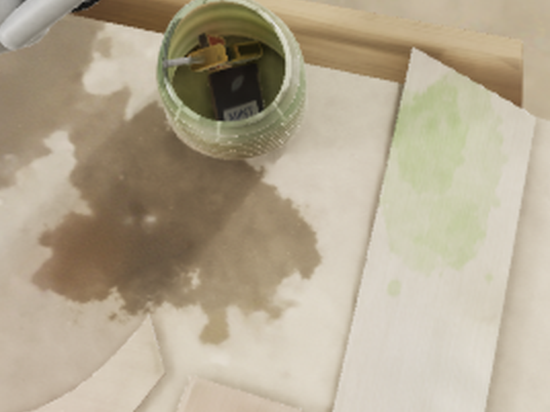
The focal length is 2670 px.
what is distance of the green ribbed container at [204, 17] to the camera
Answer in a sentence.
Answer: The camera's distance to the green ribbed container at [204, 17] comes out to 278 centimeters.
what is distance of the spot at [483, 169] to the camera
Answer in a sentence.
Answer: The camera's distance to the spot at [483, 169] comes out to 285 centimeters.
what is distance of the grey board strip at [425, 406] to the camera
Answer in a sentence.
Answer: The camera's distance to the grey board strip at [425, 406] comes out to 281 centimeters.
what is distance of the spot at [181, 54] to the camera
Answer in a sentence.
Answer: The camera's distance to the spot at [181, 54] comes out to 284 centimeters.
